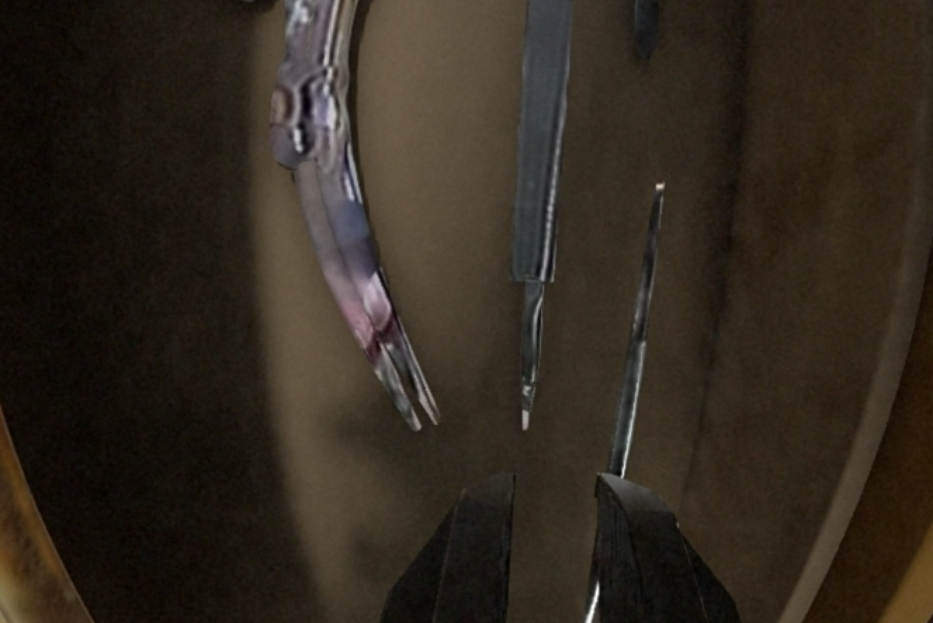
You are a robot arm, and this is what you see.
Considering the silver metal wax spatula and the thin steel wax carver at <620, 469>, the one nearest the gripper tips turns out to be the thin steel wax carver.
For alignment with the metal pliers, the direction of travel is left.
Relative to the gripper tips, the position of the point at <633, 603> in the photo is lower.
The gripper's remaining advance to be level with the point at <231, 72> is 1 in.
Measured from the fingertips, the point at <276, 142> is 3 in away.
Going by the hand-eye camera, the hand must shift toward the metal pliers up.
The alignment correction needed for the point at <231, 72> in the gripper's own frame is 3 in left and 3 in up.
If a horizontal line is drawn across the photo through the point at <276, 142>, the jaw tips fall below it.
